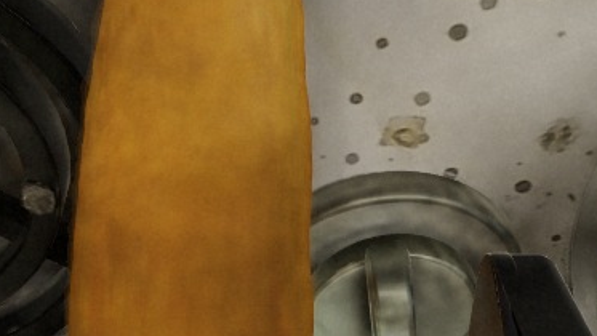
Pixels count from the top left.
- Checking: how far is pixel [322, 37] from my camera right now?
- 0.153 meters
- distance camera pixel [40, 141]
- 0.142 meters
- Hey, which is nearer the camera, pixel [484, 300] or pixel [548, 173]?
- Pixel [484, 300]
